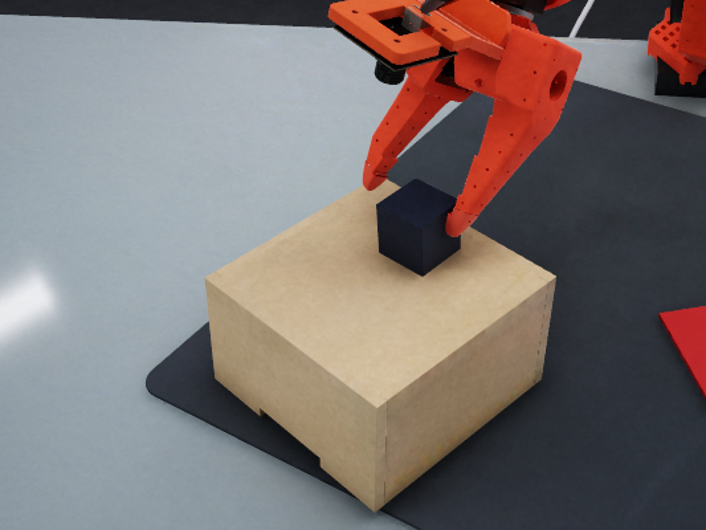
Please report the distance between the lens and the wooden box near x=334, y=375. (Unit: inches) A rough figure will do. 19 in
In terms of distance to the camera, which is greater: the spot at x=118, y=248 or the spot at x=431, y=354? the spot at x=118, y=248
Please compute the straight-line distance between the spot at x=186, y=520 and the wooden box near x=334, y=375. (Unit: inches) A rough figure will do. 4 in
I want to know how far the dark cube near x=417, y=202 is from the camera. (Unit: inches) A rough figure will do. 20 in
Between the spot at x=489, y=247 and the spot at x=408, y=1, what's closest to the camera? the spot at x=408, y=1
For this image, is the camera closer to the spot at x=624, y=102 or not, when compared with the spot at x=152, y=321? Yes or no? no
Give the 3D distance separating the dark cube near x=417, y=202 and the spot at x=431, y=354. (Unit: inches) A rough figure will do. 3 in
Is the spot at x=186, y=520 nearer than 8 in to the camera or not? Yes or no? no
